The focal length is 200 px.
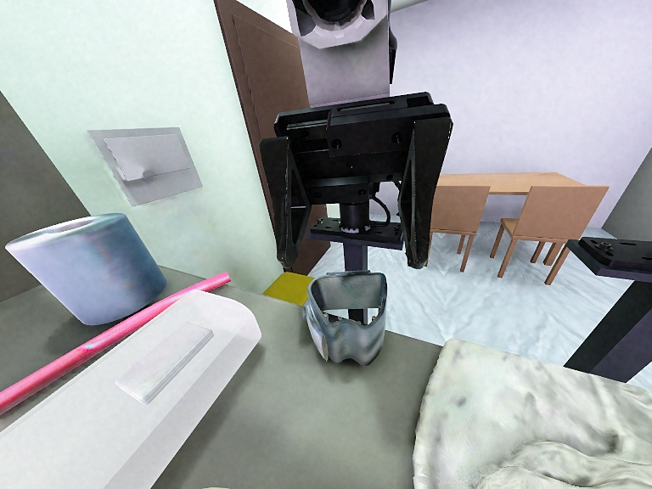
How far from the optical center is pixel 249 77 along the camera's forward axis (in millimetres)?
1249

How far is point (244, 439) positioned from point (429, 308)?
192.6 cm

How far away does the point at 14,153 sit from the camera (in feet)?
0.614

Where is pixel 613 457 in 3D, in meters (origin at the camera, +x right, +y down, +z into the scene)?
(0.093, 0.069, 0.065)

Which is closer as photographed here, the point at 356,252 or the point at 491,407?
the point at 491,407

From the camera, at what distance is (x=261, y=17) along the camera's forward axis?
4.237 feet

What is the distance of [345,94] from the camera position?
123 mm

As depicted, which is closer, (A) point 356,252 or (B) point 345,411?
(B) point 345,411

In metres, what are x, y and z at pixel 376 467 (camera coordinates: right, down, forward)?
(0.018, 0.081, 0.073)

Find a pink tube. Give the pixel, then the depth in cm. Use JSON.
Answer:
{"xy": [74, 361], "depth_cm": 11.7}

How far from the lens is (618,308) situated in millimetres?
327

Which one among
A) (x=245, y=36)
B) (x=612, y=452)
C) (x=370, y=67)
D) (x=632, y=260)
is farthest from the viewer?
(x=245, y=36)

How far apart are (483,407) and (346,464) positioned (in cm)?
5.8

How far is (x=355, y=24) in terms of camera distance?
0.241 ft

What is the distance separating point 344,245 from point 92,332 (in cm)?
37.8

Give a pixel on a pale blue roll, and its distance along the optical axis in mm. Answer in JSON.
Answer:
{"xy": [83, 255], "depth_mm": 129}

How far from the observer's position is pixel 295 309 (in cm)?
14.3

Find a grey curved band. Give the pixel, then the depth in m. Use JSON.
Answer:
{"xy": [355, 294], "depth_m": 0.130}

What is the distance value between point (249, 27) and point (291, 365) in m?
1.809

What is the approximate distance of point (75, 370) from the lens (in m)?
0.119
